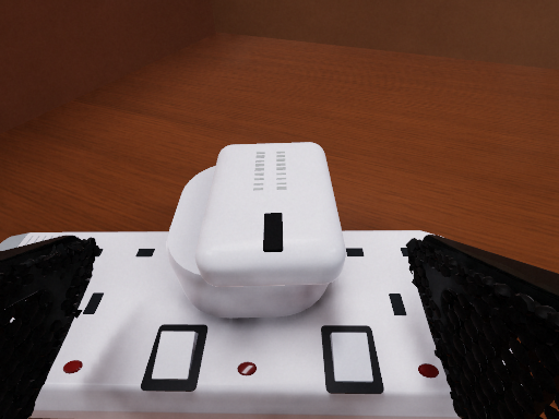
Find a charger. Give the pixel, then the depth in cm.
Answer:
(277, 193), 8.6 cm

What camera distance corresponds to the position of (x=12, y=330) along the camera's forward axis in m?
0.059

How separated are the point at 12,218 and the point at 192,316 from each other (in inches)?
6.16

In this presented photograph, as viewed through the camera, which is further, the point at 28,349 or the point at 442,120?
the point at 442,120

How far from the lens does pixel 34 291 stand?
64 millimetres

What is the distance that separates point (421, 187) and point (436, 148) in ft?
0.164

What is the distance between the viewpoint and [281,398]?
85 millimetres

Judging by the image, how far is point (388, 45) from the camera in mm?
374

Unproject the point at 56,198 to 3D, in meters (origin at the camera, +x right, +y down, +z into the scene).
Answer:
(-0.146, -0.007, 0.190)

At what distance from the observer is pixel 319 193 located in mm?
85

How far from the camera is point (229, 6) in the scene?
431mm

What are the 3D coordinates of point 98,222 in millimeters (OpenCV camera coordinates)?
(-107, 7, 173)

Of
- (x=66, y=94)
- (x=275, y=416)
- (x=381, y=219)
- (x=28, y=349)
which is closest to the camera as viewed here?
(x=28, y=349)

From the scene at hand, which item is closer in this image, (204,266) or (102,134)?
(204,266)

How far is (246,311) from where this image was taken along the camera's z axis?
0.093 meters

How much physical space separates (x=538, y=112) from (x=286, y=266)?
302 millimetres

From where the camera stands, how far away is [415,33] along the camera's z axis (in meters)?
0.353

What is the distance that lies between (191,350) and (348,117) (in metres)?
0.225
